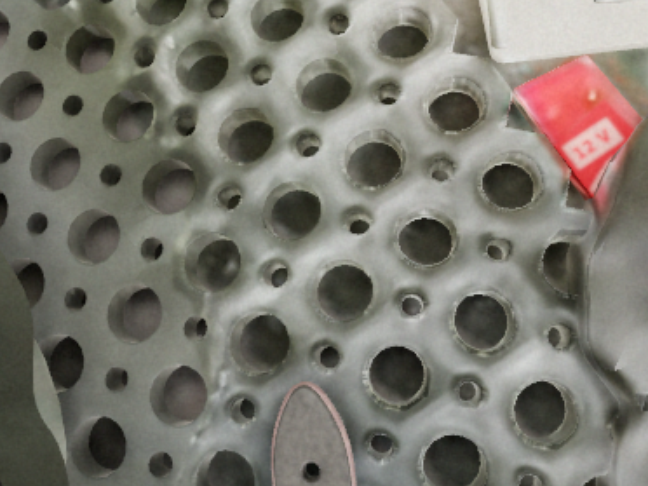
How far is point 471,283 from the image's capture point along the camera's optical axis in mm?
228

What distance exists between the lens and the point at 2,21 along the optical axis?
0.951 ft

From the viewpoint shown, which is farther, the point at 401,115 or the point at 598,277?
the point at 401,115

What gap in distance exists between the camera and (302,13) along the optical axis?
267 millimetres

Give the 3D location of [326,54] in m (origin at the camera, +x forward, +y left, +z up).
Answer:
(0.250, -0.001, 0.077)

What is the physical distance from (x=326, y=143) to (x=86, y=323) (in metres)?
0.12

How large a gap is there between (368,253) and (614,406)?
0.10m

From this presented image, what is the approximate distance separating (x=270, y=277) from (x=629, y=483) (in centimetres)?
14.7

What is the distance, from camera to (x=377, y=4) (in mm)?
250

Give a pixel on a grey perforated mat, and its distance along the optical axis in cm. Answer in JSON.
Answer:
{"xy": [67, 103], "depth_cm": 26.7}

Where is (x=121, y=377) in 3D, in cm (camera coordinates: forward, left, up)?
(25.6, 8.6, -5.7)

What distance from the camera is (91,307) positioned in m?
0.25

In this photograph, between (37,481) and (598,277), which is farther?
(598,277)

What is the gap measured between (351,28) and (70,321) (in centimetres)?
16.6

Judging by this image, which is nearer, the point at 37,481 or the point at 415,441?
the point at 37,481

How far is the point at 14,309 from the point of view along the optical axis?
0.16 metres

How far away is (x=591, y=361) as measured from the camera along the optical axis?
0.697 feet

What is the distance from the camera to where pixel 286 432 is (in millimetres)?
222
